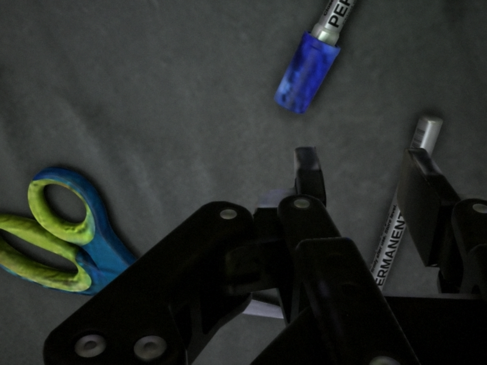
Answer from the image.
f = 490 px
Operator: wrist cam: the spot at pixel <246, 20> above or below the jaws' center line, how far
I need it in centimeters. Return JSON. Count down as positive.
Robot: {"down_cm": -3.5}
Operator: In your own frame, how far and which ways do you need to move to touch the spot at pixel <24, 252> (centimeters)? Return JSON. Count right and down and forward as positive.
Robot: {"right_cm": -19.1, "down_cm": 11.7, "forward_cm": 10.8}
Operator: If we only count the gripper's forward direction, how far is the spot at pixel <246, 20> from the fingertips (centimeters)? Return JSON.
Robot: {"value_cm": 9.7}
